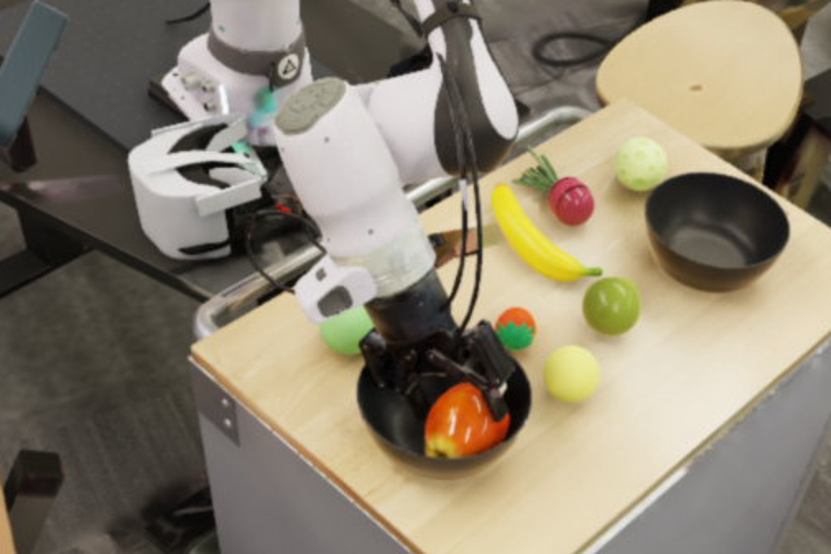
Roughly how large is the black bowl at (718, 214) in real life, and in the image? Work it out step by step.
True size ≈ 17.2 cm
Edge pixels: (646, 233), (789, 233)
Size in pixels = 789 − 646 = 143 px
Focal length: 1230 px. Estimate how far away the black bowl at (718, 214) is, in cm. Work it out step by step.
Distance from the camera = focal length × true size / size in pixels = 1230 × 17.2 / 143 = 147.9 cm
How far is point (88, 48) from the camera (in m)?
1.783
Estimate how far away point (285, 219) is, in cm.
161.9
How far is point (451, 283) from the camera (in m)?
1.396
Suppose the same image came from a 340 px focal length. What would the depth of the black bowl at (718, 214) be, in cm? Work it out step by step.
Distance from the camera = focal length × true size / size in pixels = 340 × 17.2 / 143 = 40.9 cm
